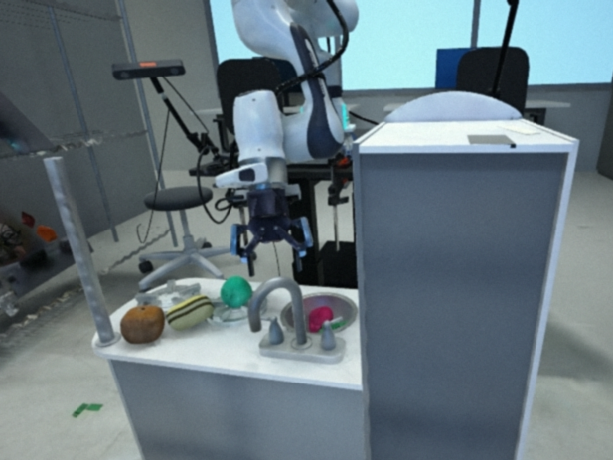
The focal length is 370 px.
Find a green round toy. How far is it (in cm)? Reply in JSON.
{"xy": [232, 298], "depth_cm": 77.6}
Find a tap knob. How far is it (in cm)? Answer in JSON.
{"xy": [275, 340], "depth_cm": 67.6}
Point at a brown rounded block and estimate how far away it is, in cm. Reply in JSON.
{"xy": [141, 329], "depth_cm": 70.1}
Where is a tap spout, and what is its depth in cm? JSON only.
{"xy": [256, 296], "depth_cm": 58.0}
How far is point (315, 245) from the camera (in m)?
1.121
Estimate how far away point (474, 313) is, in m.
0.529
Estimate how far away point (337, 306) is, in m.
0.859
